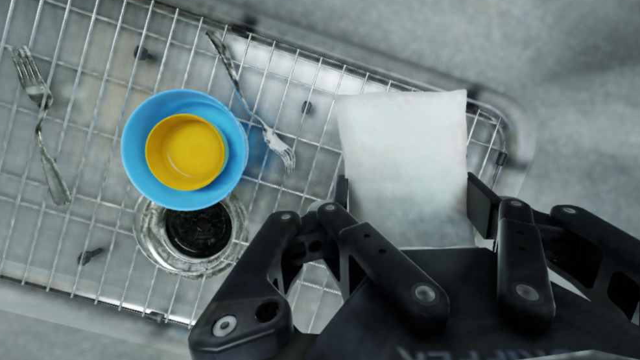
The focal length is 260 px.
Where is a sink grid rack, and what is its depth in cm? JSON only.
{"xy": [85, 257], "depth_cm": 29.3}
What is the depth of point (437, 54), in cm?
23.8
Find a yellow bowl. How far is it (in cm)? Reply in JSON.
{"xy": [193, 158], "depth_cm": 28.3}
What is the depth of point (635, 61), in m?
0.161
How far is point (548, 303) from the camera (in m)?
0.062
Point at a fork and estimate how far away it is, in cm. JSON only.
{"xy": [47, 165], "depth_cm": 27.7}
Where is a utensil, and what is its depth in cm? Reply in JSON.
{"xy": [268, 137], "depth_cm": 28.5}
